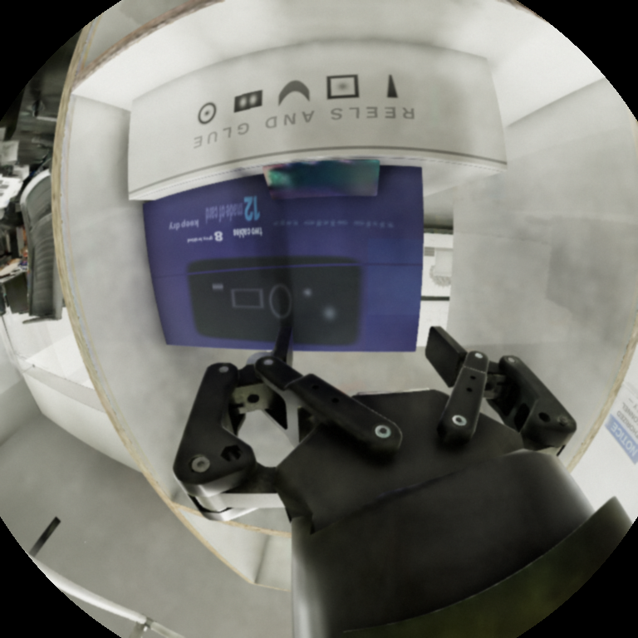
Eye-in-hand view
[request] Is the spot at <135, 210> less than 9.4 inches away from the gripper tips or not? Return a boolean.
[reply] true
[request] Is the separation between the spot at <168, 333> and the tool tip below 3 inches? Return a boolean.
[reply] false
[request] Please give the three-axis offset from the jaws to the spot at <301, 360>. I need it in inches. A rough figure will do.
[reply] 2 inches to the left, 5 inches down, 7 inches forward
